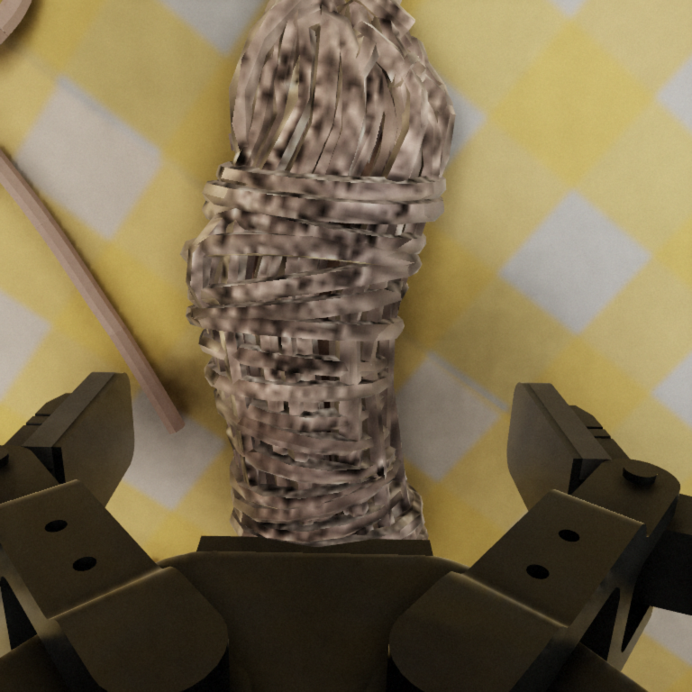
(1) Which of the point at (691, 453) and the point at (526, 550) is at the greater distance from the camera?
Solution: The point at (691, 453)
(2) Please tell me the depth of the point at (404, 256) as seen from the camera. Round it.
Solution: Roughly 14 cm
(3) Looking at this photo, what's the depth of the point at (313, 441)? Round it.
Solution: Roughly 14 cm
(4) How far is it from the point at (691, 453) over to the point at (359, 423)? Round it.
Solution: Roughly 11 cm
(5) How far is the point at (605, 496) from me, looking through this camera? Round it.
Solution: Roughly 10 cm
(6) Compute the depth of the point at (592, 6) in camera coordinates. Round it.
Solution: Roughly 15 cm
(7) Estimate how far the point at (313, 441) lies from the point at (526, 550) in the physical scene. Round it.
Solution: Roughly 7 cm
